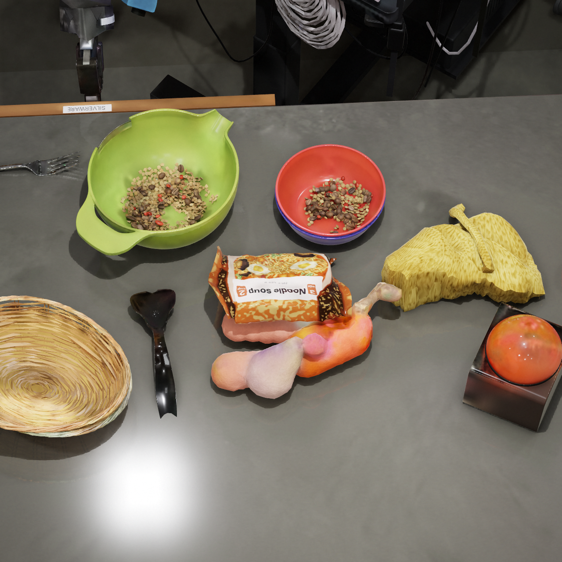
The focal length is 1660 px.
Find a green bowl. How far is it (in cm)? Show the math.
Location: (209, 162)
Edge pixels: (88, 187), (239, 170)
Span in the image = sqrt((239 - 88)^2 + (187 - 170)^2) = 152 px
Physical span ≈ 19.0 cm
Distance from the camera = focal length * physical span / span in the image = 1660 * 19.0 / 152 = 207.5 cm
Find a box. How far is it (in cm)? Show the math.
Location: (526, 365)
Edge pixels: (478, 350), (558, 382)
Span in the image = sqrt((558 - 478)^2 + (382 - 350)^2) = 86 px
Physical span ≈ 10.0 cm
Distance from the camera = focal length * physical span / span in the image = 1660 * 10.0 / 86 = 193.0 cm
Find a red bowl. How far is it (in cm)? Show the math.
Location: (338, 163)
Edge pixels: (275, 190), (385, 190)
Span in the image = 385 - 275 = 110 px
Physical span ≈ 14.0 cm
Distance from the camera = focal length * physical span / span in the image = 1660 * 14.0 / 110 = 211.3 cm
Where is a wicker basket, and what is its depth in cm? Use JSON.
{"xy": [80, 396], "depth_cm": 199.1}
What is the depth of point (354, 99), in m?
3.384
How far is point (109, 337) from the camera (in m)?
1.963
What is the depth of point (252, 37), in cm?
346.5
